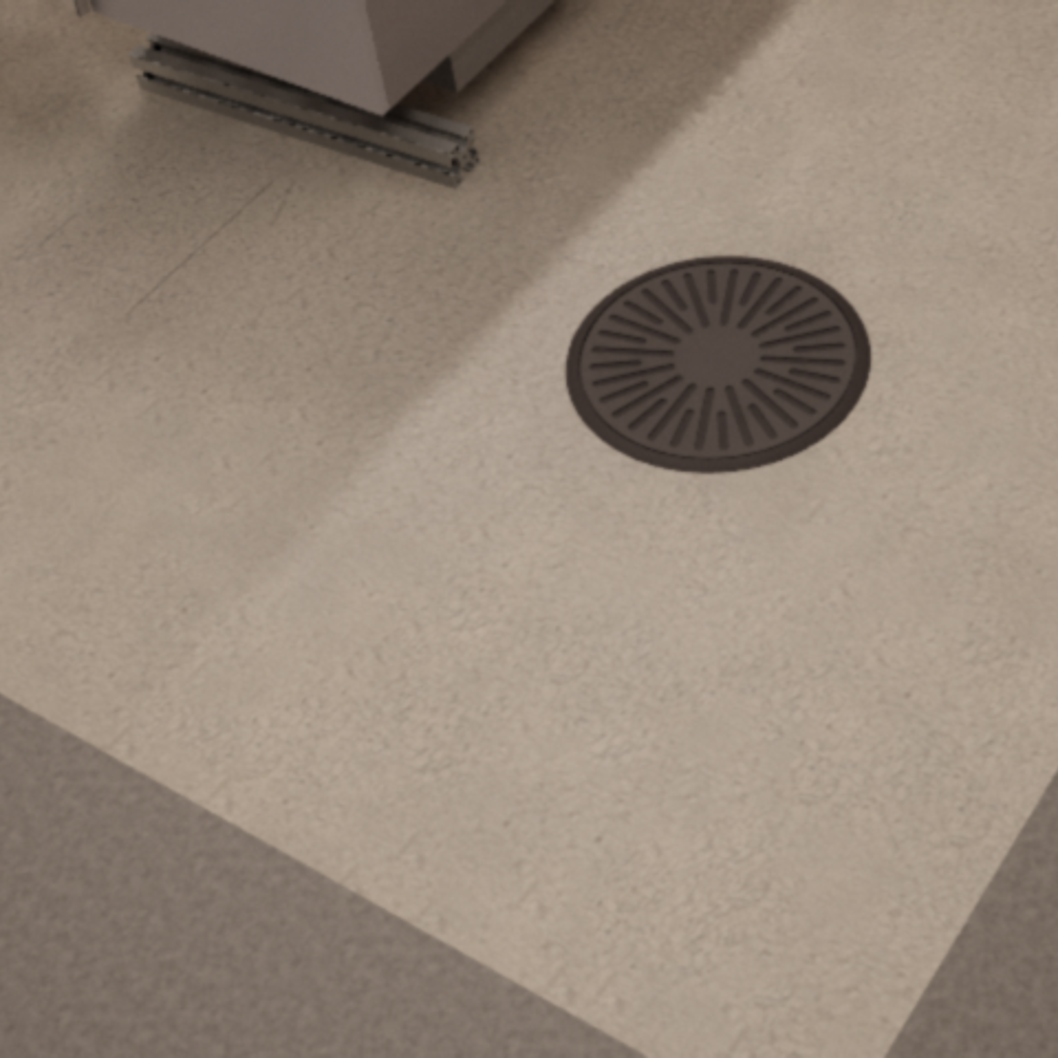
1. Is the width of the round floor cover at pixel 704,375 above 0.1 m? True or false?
True.
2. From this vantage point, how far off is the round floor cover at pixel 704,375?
Approx. 1.53 m.
